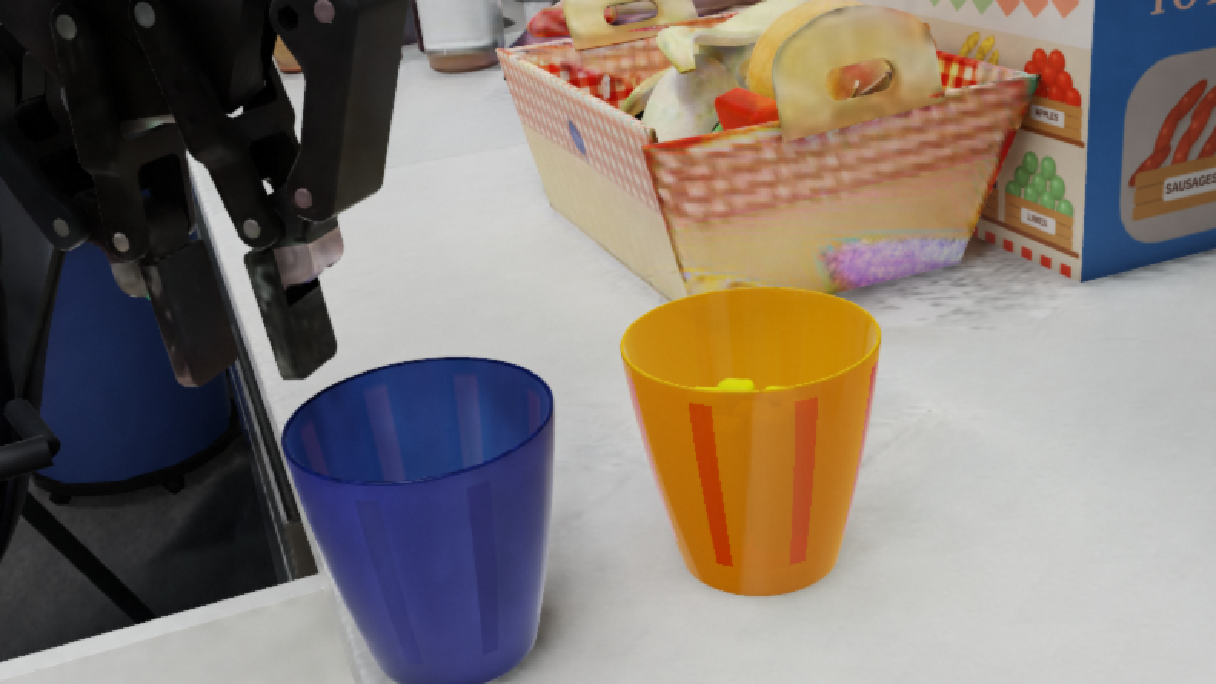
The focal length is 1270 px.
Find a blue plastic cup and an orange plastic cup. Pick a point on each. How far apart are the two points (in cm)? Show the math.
Blue plastic cup: pixel (425, 564), depth ≈ 34.1 cm
Orange plastic cup: pixel (755, 531), depth ≈ 38.1 cm
Gap in the image plane ≈ 9.5 cm
Depth gap = 38.1 − 34.1 = 4.0 cm
Distance = √(gap in the image plane² + depth gap²) = √(9.5² + 4.0²) = 10.3 cm
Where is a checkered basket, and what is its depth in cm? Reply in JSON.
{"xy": [926, 152], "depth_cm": 58.7}
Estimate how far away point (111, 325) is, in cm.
217.4
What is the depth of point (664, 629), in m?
0.391
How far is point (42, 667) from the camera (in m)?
0.523
